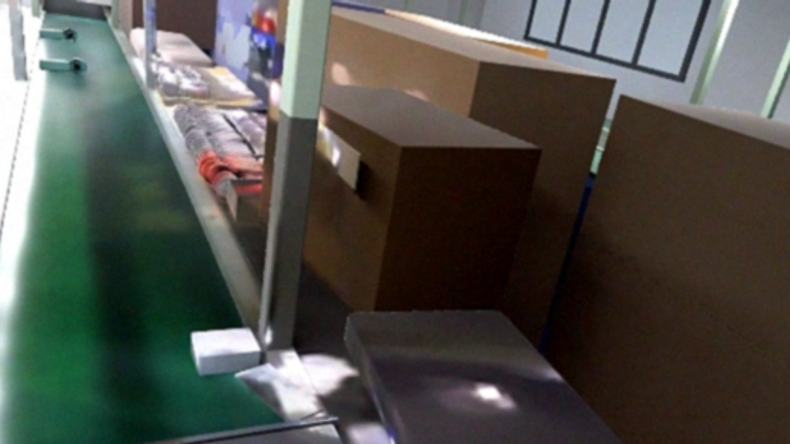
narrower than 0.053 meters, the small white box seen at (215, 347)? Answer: No.
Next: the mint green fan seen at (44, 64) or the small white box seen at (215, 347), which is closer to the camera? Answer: The small white box.
